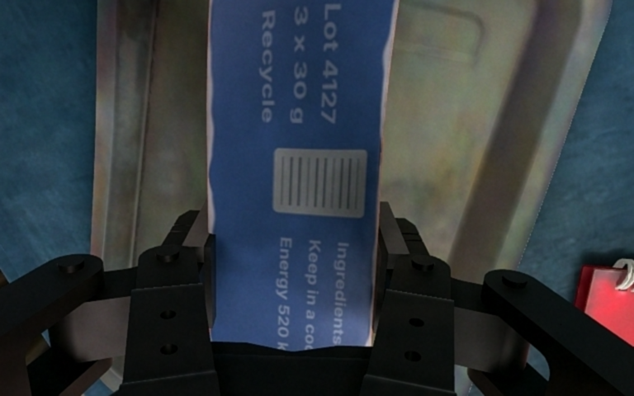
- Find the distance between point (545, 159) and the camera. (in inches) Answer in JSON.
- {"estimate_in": 8.3}
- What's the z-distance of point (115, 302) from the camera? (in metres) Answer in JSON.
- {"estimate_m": 0.106}
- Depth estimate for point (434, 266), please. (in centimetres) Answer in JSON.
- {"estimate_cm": 11.5}
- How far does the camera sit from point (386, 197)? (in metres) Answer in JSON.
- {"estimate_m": 0.238}
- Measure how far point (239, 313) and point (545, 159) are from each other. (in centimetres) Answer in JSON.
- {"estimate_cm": 14.4}
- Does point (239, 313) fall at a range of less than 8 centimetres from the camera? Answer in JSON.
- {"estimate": false}
